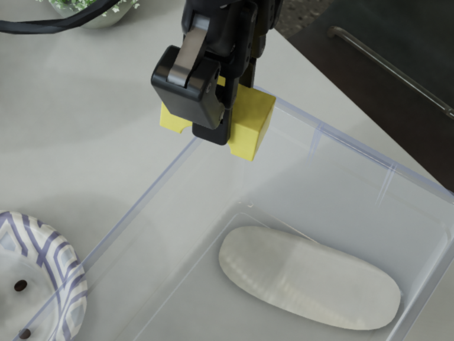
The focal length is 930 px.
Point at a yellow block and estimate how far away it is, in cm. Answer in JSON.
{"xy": [253, 106], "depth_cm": 53.5}
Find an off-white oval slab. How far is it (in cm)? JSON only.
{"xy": [323, 288], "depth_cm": 72.7}
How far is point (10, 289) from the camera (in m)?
0.720
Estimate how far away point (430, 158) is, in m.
1.209
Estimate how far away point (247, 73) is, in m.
0.533
